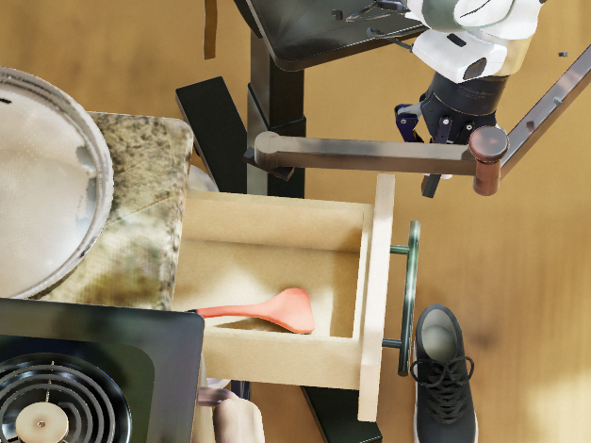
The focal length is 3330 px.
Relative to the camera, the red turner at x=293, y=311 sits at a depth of 11.6 ft.
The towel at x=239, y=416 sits 10.8 ft from the camera.
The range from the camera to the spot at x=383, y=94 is 15.2 ft.
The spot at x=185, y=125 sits 11.6 ft from the camera.
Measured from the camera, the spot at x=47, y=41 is 15.3 ft away.
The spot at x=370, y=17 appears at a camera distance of 11.1 ft.
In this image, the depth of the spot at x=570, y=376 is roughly 14.4 ft.
